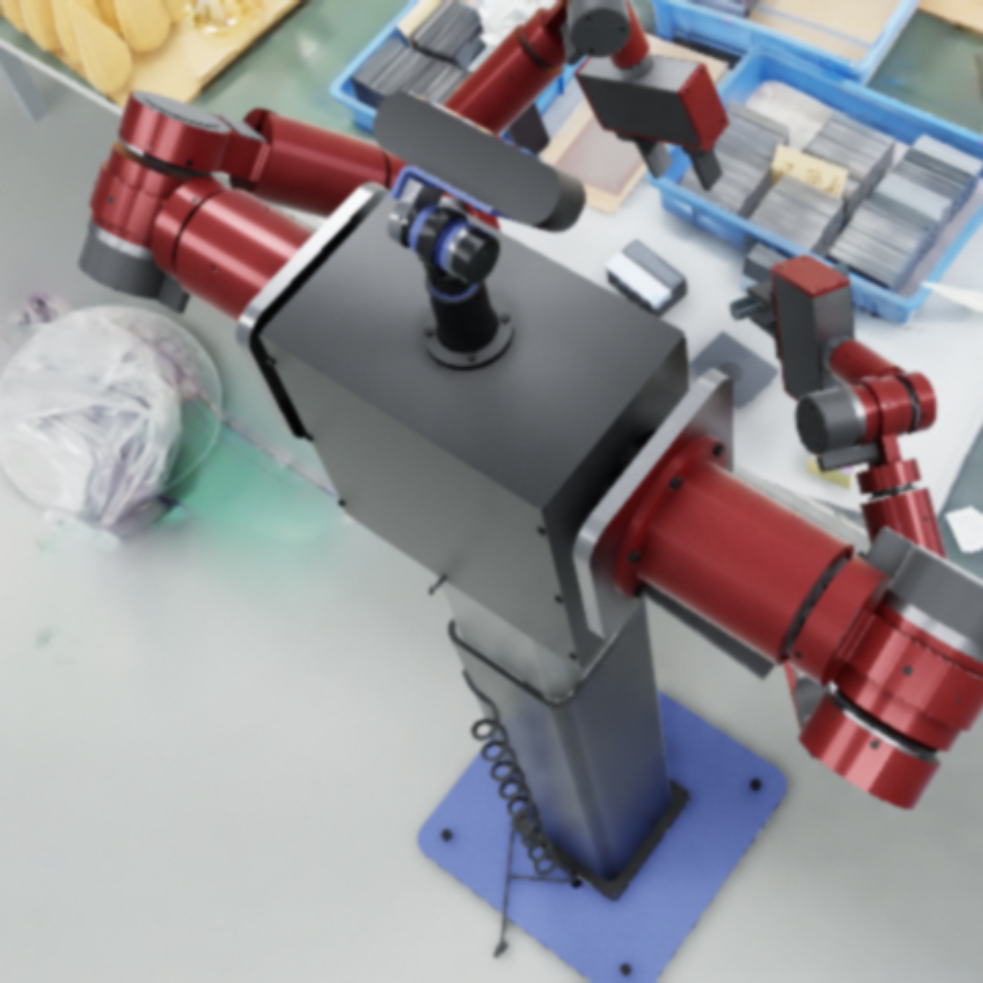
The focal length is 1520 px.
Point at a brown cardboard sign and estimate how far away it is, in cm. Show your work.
Location: (799, 164)
Edge pixels: (772, 163), (844, 184)
Apparent span = √((844 - 772)² + (184 - 163)²) = 75 px
True span ≈ 9.2 cm
Distance = focal length · true span / apparent span = 1520 · 9.2 / 75 = 186.5 cm
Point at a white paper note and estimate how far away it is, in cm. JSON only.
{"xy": [975, 537], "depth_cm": 162.7}
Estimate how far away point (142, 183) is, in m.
1.370
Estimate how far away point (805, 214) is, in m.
1.792
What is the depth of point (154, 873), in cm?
238.0
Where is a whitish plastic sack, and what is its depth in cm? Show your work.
Location: (78, 447)
Edge pixels: (22, 492), (185, 329)
Apparent span = √((185 - 22)² + (492 - 329)²) = 231 px
True span ≈ 40.9 cm
Distance = focal length · true span / apparent span = 1520 · 40.9 / 231 = 269.1 cm
